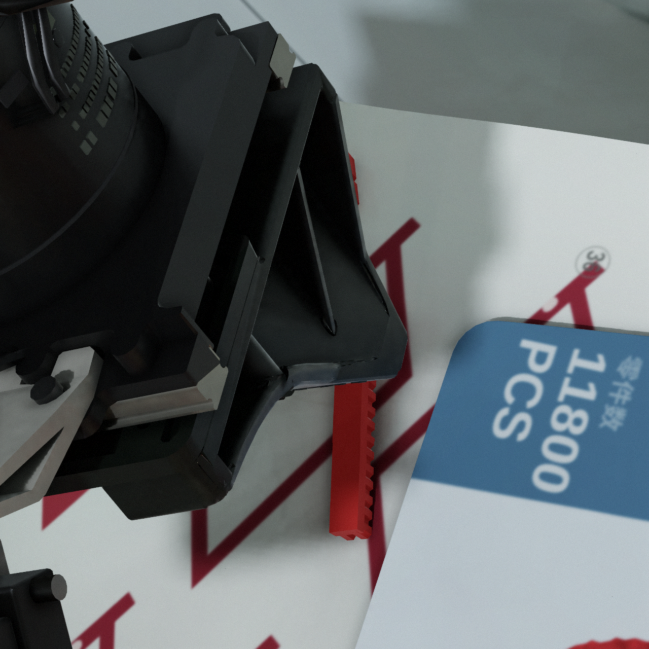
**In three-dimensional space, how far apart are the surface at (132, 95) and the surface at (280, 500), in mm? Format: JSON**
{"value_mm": 150}

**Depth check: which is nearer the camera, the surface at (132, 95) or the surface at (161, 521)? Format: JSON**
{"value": "surface at (132, 95)"}

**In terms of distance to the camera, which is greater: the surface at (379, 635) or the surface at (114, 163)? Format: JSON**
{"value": "surface at (379, 635)"}

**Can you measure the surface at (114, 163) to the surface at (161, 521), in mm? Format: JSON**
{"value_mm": 165}

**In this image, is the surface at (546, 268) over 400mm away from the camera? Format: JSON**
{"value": true}

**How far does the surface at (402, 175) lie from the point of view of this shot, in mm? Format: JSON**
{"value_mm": 576}

